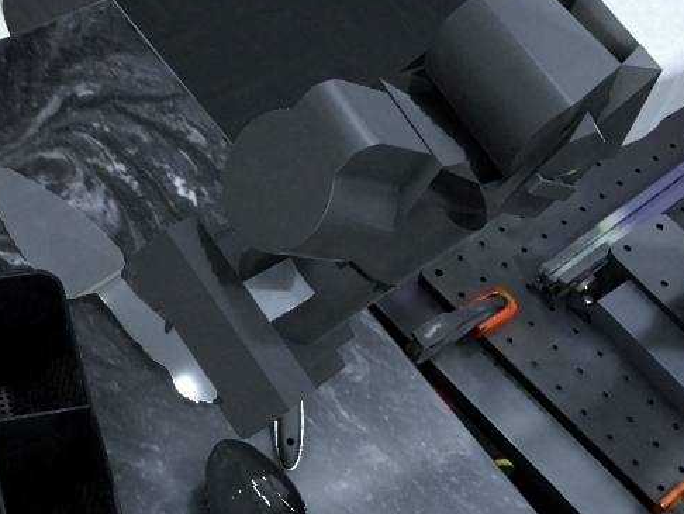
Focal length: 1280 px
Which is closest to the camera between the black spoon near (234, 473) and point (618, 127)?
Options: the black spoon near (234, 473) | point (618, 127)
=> point (618, 127)
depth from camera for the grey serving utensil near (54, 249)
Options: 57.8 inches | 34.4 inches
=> 34.4 inches
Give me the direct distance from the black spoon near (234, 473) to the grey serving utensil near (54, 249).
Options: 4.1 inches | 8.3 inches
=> 8.3 inches
